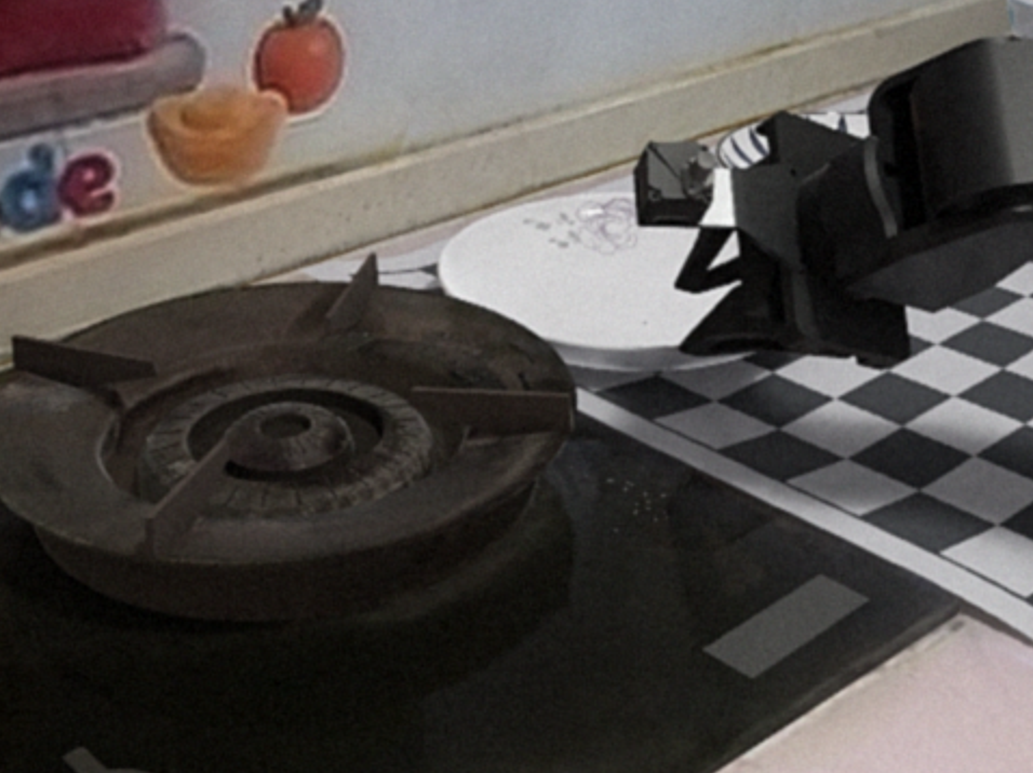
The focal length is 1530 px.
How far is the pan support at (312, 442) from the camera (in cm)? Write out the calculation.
Actual span ≈ 24.3 cm
Edges: (13, 511), (574, 383)
Span in pixels = √((574 − 13)² + (511 − 383)²) = 575 px
Depth = focal length × actual span ÷ span in pixels = 1530 × 24.3 ÷ 575 = 64.7 cm
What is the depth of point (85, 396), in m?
0.688
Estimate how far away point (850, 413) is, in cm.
74.4
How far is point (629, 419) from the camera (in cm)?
72.6
